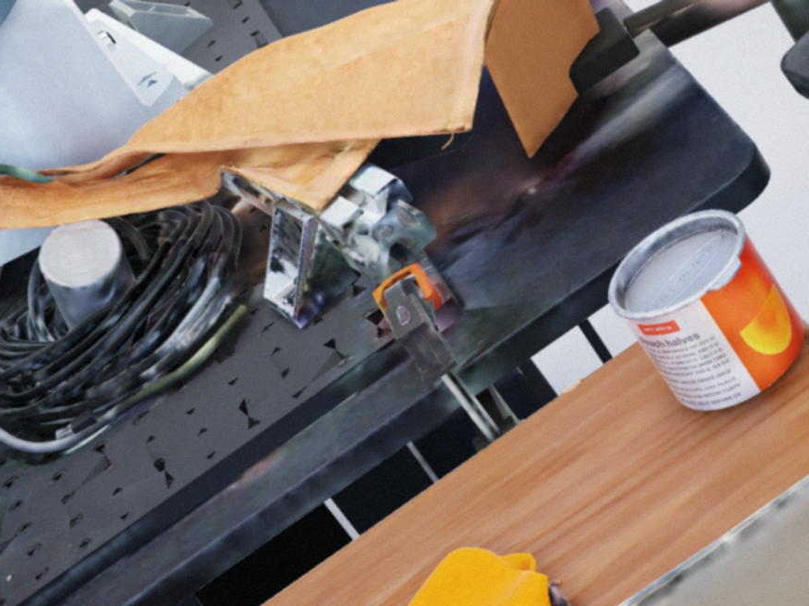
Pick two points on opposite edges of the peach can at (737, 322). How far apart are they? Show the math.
Physical span ≈ 6.2 cm
Opposite edges: (661, 375), (783, 291)
Span in the image = √((783 − 661)² + (375 − 291)²) = 148 px
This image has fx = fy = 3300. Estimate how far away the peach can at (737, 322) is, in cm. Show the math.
Depth = focal length × physical span ÷ span in the image = 3300 × 6.2 ÷ 148 = 138.2 cm
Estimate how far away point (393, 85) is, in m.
1.636
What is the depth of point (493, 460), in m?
1.464
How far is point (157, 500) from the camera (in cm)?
158.5
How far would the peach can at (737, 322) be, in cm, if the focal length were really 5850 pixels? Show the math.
Depth = focal length × physical span ÷ span in the image = 5850 × 6.2 ÷ 148 = 245.1 cm
